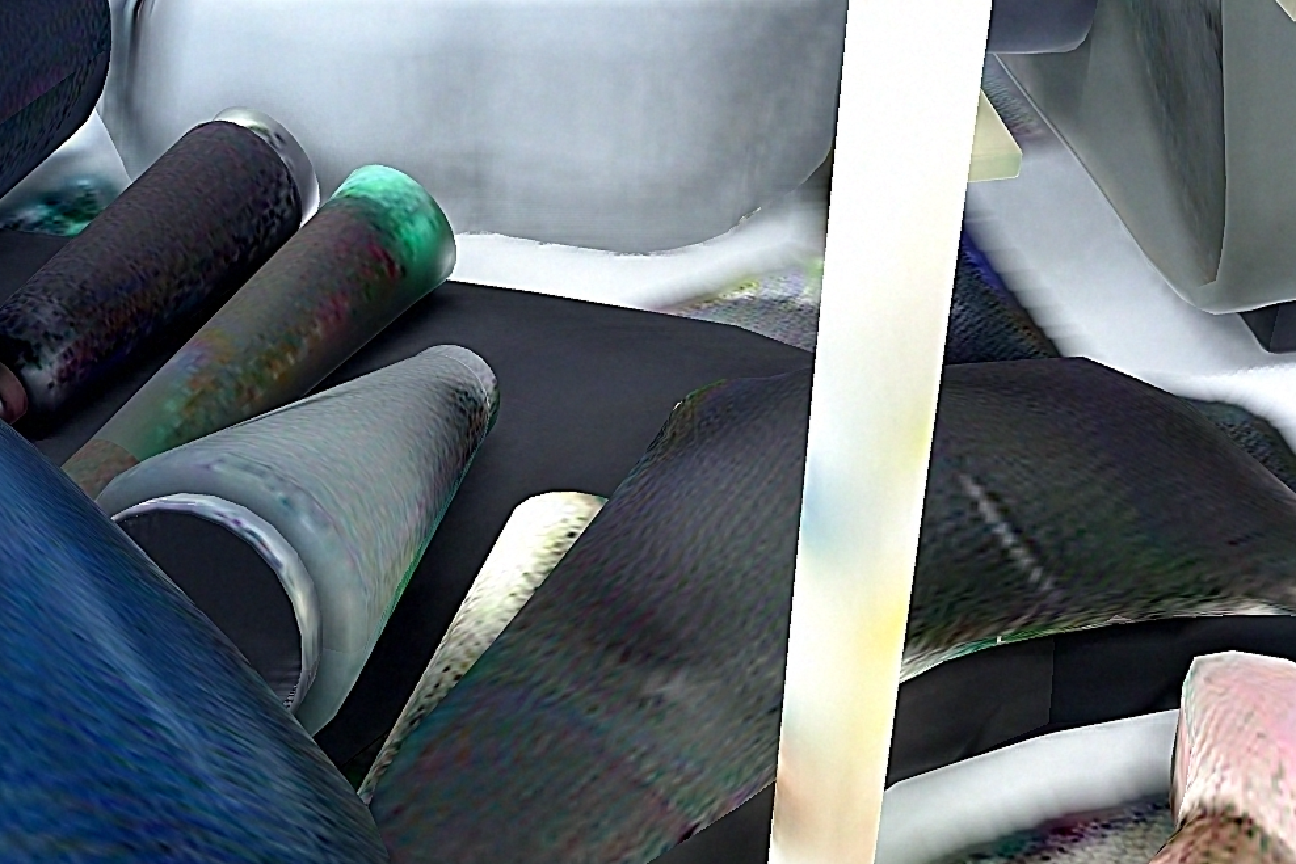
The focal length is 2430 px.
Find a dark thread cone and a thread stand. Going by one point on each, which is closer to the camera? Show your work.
Dark thread cone: at (214, 181), depth ≈ 54.4 cm
Thread stand: at (844, 695), depth ≈ 33.4 cm
Comparison: 33.4 < 54.4
Closer to the camera: thread stand
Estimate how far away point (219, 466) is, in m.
0.420
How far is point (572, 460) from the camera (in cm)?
51.9
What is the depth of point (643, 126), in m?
0.567
